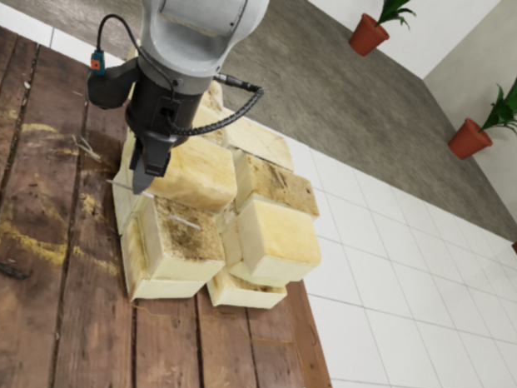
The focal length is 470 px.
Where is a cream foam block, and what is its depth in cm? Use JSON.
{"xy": [170, 259], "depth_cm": 59.9}
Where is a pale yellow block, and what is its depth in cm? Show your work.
Pixel: (243, 292)
Endpoints: (207, 285), (286, 289)
Span in pixels = sqrt((286 - 207)^2 + (289 - 285)^2) = 79 px
Real span ≈ 13.2 cm
Distance = focal length * real span / span in pixels = 470 * 13.2 / 79 = 78.5 cm
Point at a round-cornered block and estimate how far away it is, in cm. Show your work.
Pixel: (275, 241)
Endpoints: (272, 204), (287, 280)
Span in pixels = sqrt((287 - 272)^2 + (280 - 204)^2) = 77 px
Real span ≈ 11.9 cm
Distance = focal length * real span / span in pixels = 470 * 11.9 / 77 = 72.6 cm
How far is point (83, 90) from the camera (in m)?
0.850
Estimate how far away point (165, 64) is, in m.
0.425
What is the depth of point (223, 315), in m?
0.722
